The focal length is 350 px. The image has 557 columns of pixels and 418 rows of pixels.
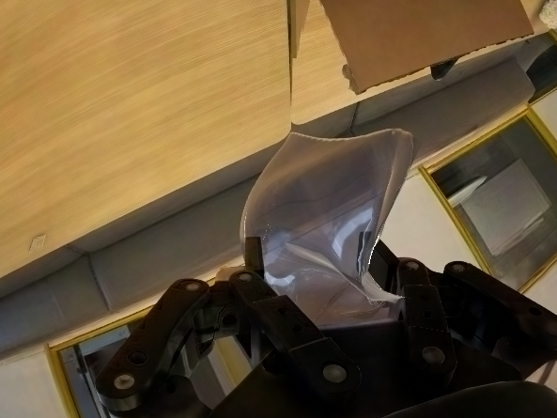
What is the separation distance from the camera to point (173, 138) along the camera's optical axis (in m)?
0.775

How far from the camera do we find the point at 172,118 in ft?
2.351

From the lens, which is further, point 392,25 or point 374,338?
point 392,25

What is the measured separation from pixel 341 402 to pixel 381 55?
310mm

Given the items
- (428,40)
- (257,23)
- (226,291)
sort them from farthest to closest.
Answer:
(257,23) > (428,40) > (226,291)

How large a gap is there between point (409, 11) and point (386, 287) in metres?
0.300

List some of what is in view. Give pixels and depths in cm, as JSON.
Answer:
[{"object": "white speckled block", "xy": [552, 8], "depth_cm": 95.3}]

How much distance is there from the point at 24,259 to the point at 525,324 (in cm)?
117.0

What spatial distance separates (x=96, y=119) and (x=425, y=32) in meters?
0.589

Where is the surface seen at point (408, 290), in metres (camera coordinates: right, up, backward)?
(0.042, -0.026, -0.105)

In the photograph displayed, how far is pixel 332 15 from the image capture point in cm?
28.5

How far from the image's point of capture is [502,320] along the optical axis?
0.323ft

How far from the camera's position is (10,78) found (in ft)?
1.378

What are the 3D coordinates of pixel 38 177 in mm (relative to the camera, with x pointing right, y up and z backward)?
(-523, 65, -642)

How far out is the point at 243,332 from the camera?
0.408 ft

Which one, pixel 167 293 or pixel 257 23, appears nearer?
pixel 167 293

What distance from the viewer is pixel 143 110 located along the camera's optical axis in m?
0.651

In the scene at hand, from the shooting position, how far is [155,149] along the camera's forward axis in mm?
778
